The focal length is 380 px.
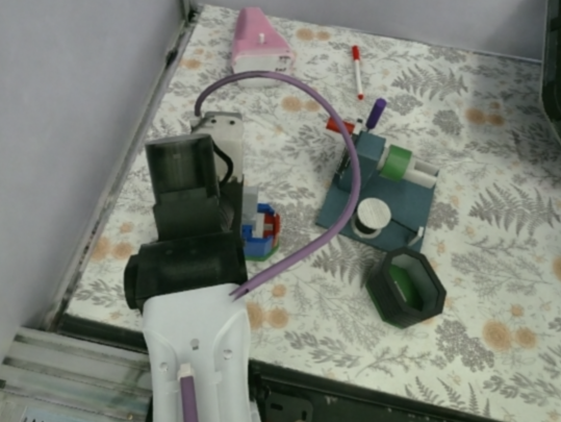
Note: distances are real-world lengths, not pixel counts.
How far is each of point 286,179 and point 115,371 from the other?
387 mm

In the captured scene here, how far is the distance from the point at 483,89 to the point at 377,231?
0.423 metres

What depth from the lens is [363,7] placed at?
2.638 feet

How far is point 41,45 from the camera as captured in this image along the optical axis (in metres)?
0.439

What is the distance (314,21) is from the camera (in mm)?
851

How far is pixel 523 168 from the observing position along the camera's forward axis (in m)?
0.704

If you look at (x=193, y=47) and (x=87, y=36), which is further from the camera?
(x=193, y=47)

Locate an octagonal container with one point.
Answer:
(389, 280)

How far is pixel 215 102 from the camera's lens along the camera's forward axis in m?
0.713

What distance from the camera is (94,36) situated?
0.544 meters

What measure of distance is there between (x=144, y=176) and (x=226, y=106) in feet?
0.680

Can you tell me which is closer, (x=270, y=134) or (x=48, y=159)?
(x=48, y=159)

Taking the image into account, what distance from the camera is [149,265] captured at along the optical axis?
0.247m

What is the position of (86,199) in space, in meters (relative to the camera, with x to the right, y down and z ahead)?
(-0.329, -0.020, 0.622)

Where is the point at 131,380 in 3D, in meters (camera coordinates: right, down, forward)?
(-0.199, 0.226, 0.500)

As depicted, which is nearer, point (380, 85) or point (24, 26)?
point (24, 26)

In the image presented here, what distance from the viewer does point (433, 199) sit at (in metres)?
0.661

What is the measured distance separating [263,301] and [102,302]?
235 mm
